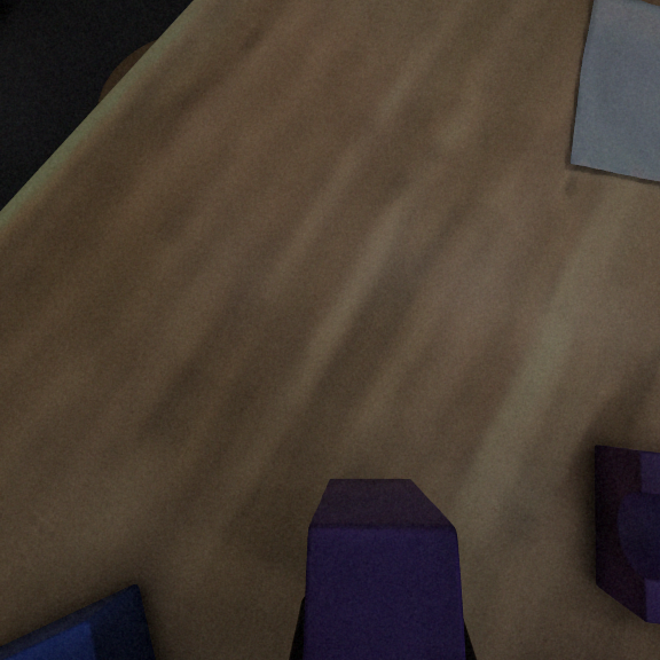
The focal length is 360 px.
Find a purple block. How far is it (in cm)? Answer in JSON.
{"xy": [391, 548], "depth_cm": 8.6}
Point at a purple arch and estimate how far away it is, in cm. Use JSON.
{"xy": [650, 582], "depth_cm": 17.0}
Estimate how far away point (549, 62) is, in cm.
28.8
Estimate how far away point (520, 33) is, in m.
0.294
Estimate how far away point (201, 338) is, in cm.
23.2
